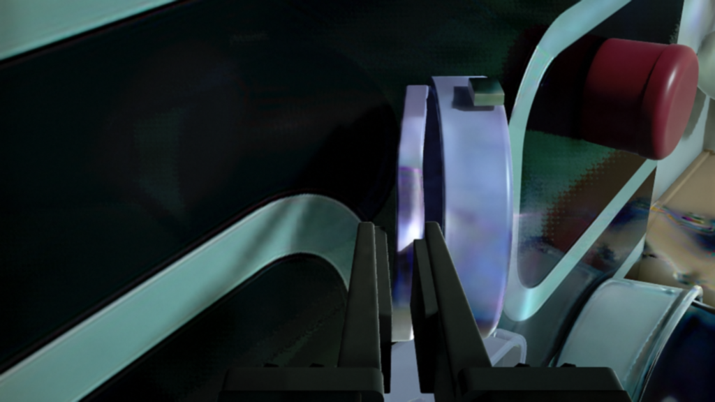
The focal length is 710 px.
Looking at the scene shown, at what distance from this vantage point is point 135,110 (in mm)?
183

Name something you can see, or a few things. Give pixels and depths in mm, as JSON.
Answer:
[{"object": "dark red cylinder", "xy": [639, 99], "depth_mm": 407}]

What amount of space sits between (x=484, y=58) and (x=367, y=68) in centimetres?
8.8

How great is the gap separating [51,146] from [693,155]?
0.829m

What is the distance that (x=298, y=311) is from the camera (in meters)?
0.264

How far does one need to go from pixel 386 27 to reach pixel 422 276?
0.124m

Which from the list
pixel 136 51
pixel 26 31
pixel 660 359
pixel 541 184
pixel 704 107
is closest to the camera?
pixel 26 31

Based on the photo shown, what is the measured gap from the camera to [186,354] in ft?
0.729

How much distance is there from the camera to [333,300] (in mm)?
280

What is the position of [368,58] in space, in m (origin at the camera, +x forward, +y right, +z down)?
(0.255, 0.004, -0.051)

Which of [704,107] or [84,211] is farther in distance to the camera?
[704,107]

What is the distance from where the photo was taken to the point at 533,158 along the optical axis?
403 millimetres

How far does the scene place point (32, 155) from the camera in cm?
16.4

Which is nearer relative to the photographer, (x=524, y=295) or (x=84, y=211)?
(x=84, y=211)

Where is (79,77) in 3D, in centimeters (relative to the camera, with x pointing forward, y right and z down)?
(16.8, -6.5, -2.9)

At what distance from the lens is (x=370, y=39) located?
253mm

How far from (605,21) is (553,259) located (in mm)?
157

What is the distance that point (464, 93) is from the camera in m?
0.225
